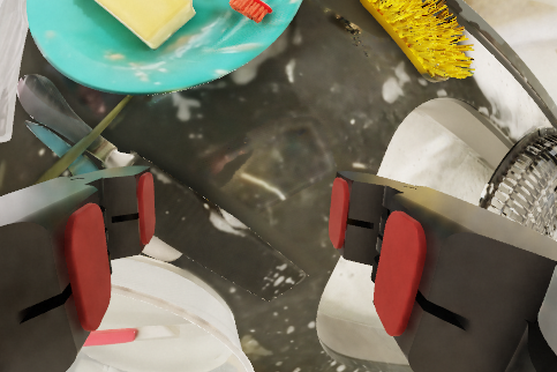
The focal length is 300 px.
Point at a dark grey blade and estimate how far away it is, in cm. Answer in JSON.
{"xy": [270, 279], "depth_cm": 27.5}
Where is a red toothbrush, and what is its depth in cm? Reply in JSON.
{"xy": [253, 4], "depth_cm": 17.3}
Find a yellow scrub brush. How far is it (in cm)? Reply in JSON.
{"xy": [411, 20], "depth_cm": 17.9}
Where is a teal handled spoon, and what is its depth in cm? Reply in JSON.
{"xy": [44, 134], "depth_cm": 21.5}
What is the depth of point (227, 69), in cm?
18.3
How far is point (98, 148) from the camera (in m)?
0.214
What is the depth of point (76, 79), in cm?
17.5
